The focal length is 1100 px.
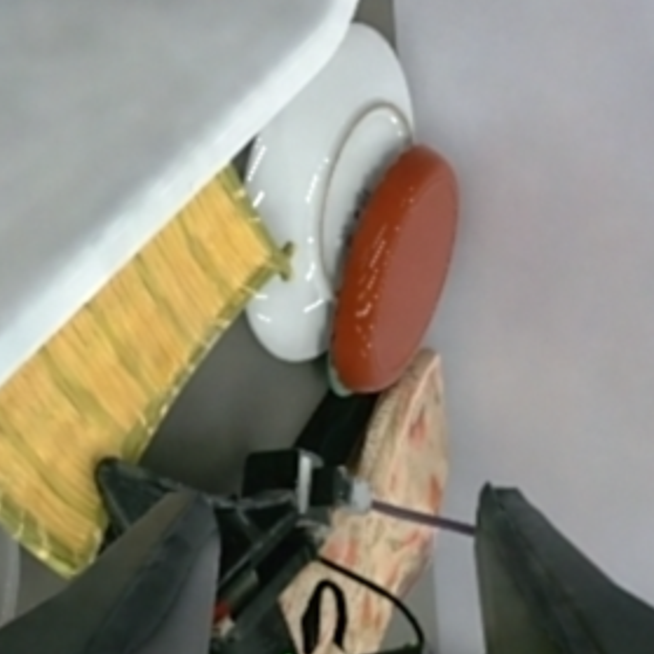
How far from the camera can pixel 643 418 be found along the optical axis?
2.714ft

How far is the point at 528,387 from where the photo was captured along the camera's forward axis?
868 mm

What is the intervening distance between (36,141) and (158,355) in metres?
0.247

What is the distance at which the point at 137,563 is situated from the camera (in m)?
0.114

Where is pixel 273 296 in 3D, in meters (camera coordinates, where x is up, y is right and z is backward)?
(0.018, -0.031, -0.636)

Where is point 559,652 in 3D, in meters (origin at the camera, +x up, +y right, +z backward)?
(-0.028, 0.020, -0.095)

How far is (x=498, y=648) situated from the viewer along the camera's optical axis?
0.130 meters

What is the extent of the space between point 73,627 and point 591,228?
27.00 inches

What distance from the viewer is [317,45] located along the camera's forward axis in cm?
34.2

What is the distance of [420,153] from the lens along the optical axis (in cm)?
69.7

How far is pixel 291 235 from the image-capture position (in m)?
0.624

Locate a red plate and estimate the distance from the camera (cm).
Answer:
[376, 296], 66.6 cm

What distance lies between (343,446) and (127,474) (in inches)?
10.94

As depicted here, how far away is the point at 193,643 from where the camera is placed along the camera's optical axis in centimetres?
12.9
